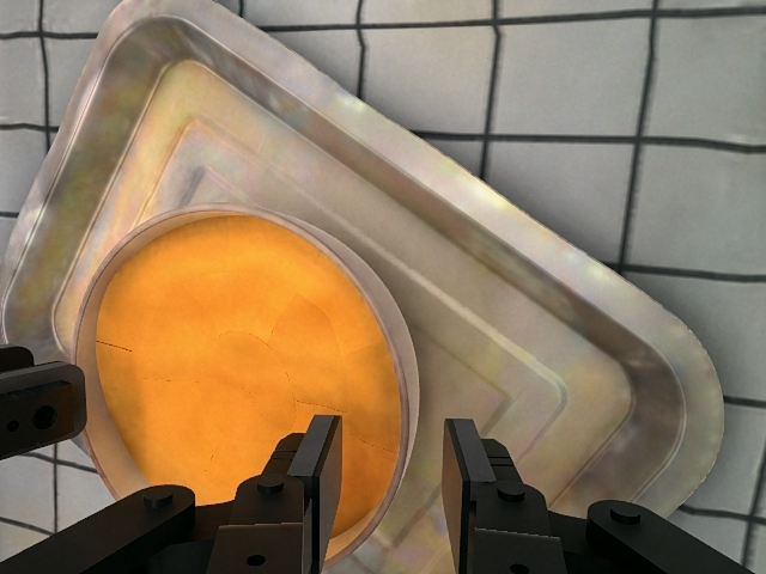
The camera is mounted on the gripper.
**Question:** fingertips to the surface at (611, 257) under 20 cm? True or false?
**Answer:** true

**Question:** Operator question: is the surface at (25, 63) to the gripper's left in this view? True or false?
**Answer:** true

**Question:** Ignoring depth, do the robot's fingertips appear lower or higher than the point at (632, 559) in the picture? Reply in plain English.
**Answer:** In the picture, the robot's fingertips appear higher than the point at (632, 559).

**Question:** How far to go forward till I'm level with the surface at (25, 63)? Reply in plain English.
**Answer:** Looking down the gripper's axis, the fingertips are behind the surface at (25, 63) by 12.8 cm.

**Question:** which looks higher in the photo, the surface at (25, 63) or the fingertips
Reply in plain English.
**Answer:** In the photo, the surface at (25, 63) appears higher than the fingertips.

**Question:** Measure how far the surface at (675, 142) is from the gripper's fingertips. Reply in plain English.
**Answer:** Right now, the surface at (675, 142) is 12.9 cm from the gripper tips.

